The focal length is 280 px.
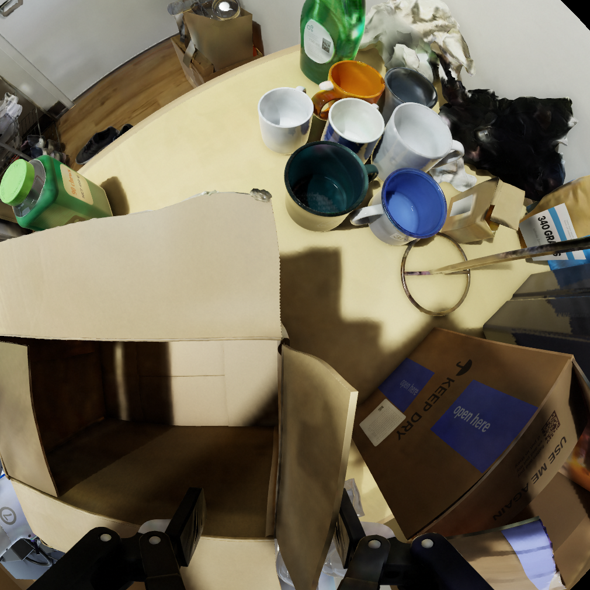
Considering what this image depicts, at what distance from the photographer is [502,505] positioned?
150 millimetres

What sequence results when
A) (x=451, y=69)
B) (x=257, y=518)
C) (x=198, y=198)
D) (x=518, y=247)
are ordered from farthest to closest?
(x=518, y=247) > (x=451, y=69) > (x=257, y=518) > (x=198, y=198)

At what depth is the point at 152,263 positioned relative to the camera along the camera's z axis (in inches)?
6.02

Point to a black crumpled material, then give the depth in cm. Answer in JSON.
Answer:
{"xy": [487, 132], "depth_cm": 38.0}

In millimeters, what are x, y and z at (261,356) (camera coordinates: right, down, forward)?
(-47, 88, 400)

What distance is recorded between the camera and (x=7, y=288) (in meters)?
0.144

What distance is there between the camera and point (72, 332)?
160 mm

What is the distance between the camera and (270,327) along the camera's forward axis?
16.9cm

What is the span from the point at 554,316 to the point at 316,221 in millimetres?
359

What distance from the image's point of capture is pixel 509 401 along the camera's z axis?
18.7 cm

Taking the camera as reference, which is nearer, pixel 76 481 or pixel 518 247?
pixel 76 481

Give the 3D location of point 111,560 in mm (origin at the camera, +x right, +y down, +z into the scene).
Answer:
(-62, 94, 53)

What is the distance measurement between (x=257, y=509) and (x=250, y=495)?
0.076 feet

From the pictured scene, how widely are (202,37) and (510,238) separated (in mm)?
1358

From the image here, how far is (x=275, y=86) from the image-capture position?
1.361 ft

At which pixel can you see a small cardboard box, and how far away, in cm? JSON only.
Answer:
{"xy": [467, 207], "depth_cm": 37.0}

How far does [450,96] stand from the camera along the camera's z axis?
0.354 metres

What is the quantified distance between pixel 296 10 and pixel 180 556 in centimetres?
123.6

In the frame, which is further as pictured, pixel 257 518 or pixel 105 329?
pixel 257 518
